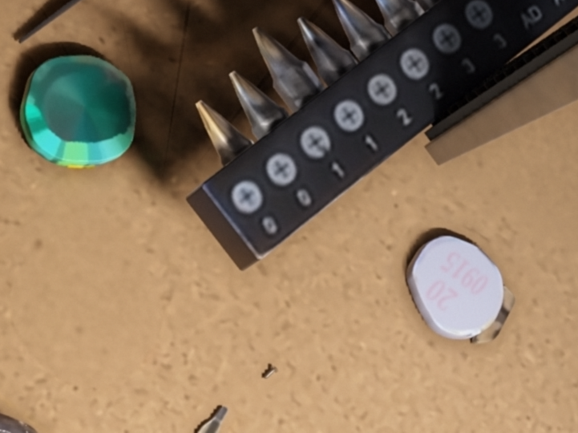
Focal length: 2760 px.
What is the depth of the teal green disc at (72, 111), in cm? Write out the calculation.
Physical size ≈ 2.1 cm
Endpoints: (20, 111), (135, 111)
Size in pixels = 135 − 20 = 115 px
Distance = focal length × physical size ÷ size in pixels = 2760 × 2.1 ÷ 115 = 50.4 cm
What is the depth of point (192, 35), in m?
0.518
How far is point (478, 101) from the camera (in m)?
0.480
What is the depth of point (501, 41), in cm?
50.6
